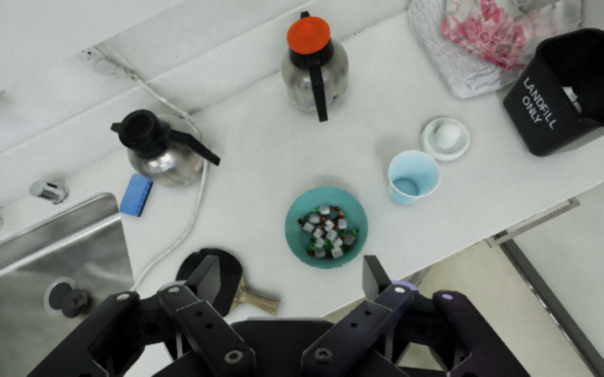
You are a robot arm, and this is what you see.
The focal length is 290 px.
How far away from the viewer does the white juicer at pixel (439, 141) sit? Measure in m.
about 0.644 meters
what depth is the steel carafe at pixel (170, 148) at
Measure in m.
about 0.634 meters
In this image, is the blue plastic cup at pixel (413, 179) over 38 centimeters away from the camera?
yes
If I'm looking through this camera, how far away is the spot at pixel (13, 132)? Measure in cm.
about 64.9 centimeters
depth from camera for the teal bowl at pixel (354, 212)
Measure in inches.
about 24.8 inches
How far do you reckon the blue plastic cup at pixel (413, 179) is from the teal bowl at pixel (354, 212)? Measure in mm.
about 154 millimeters
